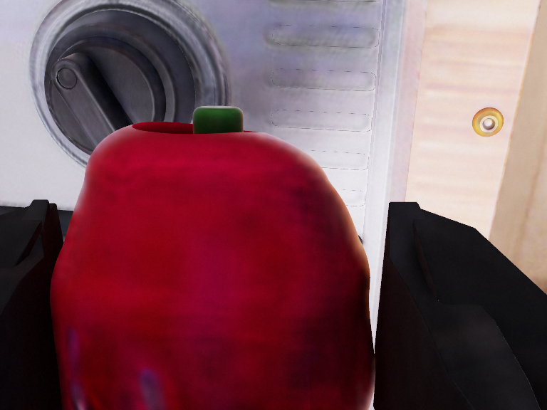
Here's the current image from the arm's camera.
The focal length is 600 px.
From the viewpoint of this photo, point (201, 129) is 6.9 centimeters away.
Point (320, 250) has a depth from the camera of 6.2 centimeters.
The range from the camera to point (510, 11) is 13.7 centimeters.
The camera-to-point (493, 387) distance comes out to 4.5 centimeters.
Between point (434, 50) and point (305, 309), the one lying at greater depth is point (434, 50).
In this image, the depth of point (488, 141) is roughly 15.0 centimeters.
